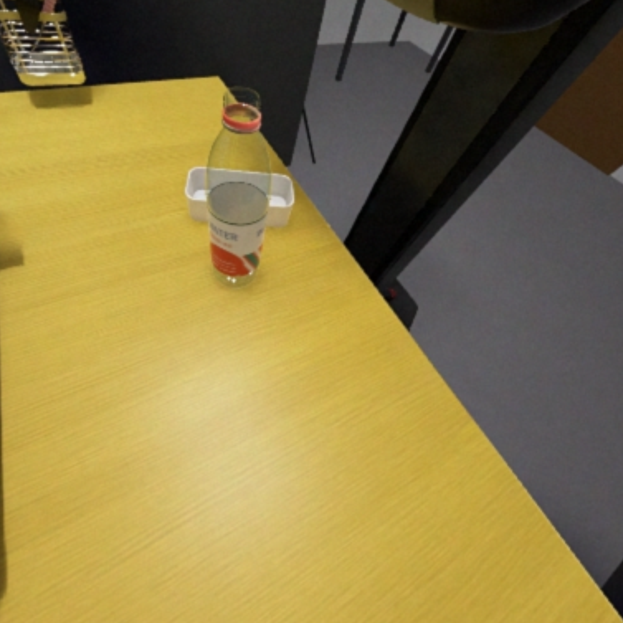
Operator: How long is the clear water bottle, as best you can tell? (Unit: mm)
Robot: ~218 millimeters
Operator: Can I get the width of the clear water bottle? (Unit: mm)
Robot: ~60 millimeters
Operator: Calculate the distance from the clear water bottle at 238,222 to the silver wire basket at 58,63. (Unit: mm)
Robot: ~567 millimeters
